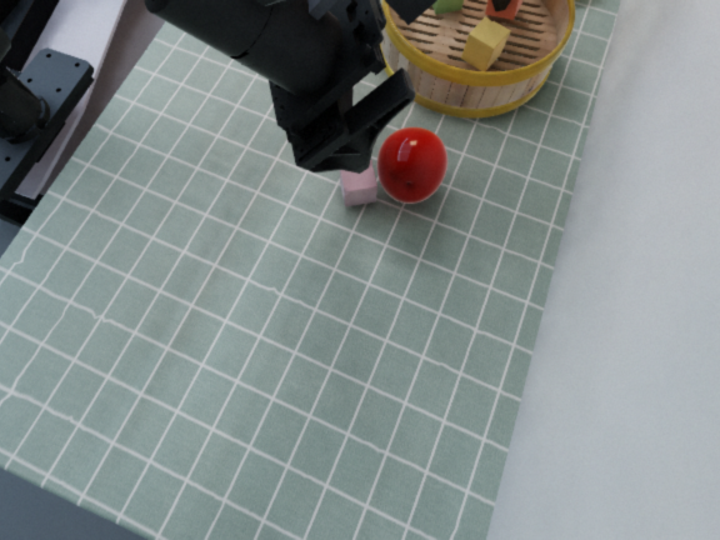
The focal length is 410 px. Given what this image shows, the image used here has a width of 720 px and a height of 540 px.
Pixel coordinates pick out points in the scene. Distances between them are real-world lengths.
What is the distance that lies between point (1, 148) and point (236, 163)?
258mm

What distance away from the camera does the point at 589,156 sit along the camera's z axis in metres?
0.461

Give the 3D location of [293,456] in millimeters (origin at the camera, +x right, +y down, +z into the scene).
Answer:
(-62, 171, 378)

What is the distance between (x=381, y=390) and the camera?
0.398m

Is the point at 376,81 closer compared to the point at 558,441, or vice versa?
the point at 558,441

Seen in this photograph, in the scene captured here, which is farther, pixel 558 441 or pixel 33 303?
pixel 33 303

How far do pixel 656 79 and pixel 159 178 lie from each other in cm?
49.9

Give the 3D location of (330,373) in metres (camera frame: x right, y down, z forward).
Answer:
(-0.029, 0.100, 0.402)

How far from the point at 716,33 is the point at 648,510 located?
321mm

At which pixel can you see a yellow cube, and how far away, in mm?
(490,33), 461 mm

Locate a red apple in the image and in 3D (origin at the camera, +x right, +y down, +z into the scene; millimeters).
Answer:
[405,174], at (43, -92, 398)

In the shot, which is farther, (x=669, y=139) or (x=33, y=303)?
(x=33, y=303)

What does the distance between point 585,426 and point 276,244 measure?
31.8cm

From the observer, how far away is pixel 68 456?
37.1cm

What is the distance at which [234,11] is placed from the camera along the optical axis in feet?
0.712

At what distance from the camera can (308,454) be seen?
37.9 cm

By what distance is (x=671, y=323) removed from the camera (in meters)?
0.234

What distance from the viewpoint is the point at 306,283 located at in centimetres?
43.0

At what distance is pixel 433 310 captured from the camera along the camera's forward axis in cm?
42.4
